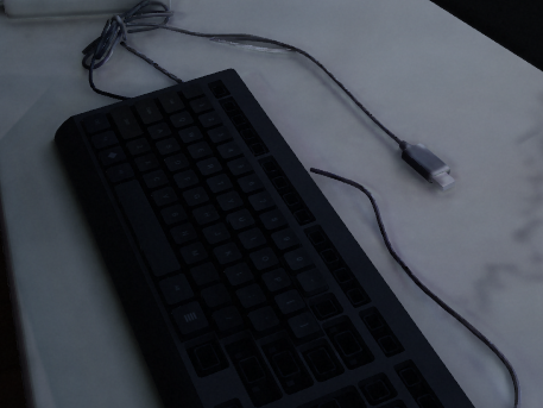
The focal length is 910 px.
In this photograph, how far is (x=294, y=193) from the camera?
62.0 cm

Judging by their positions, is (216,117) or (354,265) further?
(216,117)

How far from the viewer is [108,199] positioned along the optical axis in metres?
0.622

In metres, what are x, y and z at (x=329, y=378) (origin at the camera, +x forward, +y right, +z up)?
(0.519, 0.033, -0.099)

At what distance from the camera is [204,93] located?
27.58 inches

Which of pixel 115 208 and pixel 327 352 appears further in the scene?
pixel 115 208

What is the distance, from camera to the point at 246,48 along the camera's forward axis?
0.775 m

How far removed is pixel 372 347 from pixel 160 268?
0.141 metres

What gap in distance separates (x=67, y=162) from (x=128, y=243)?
0.104 metres

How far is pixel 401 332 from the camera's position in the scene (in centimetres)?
53.2

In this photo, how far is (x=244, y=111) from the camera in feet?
2.240

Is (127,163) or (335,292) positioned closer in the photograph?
(335,292)

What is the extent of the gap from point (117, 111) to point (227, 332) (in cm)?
22.7

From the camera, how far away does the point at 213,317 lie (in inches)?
21.28

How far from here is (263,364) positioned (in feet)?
1.731

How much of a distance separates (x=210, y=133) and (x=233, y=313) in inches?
6.55

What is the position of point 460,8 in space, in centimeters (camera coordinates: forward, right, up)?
(42.8, 8.9, 9.2)
